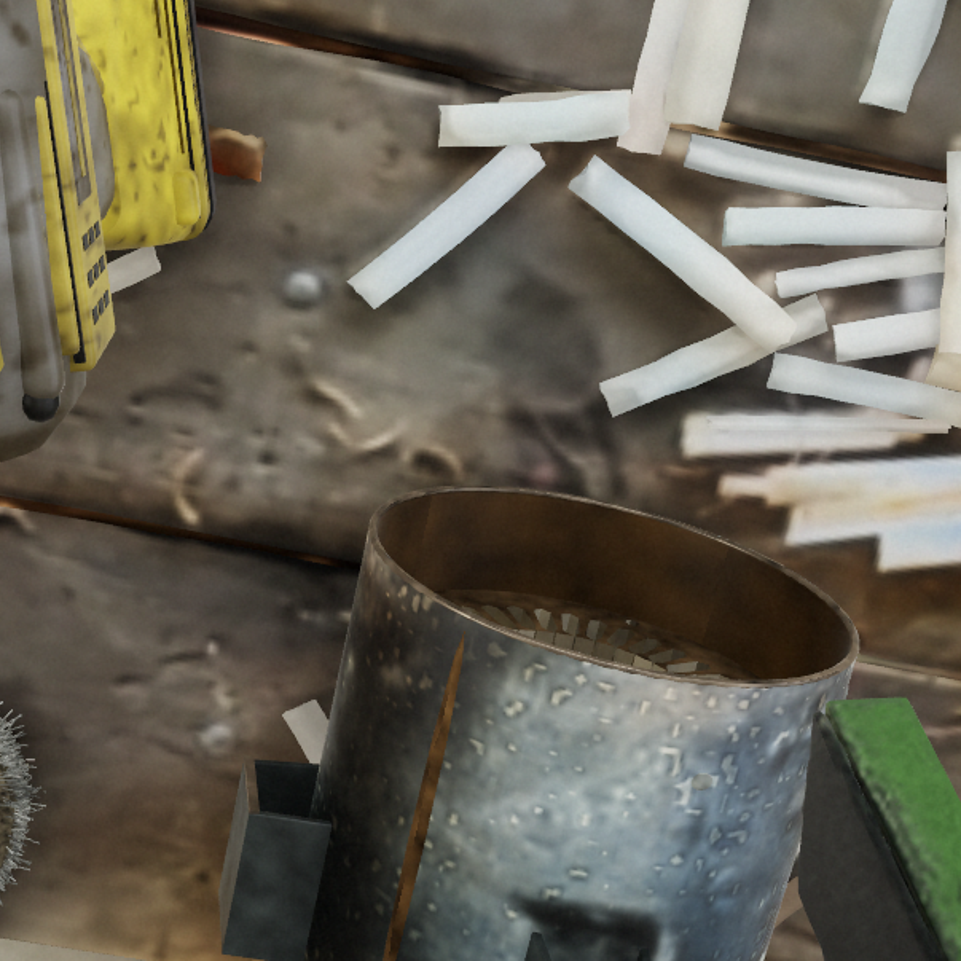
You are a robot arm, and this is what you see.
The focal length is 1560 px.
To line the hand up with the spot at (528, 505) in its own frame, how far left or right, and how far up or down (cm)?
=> 5.9 to the right, then 13.3 down
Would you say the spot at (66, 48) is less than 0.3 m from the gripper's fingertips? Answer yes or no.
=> yes
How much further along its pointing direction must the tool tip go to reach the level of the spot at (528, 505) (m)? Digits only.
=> 0.292
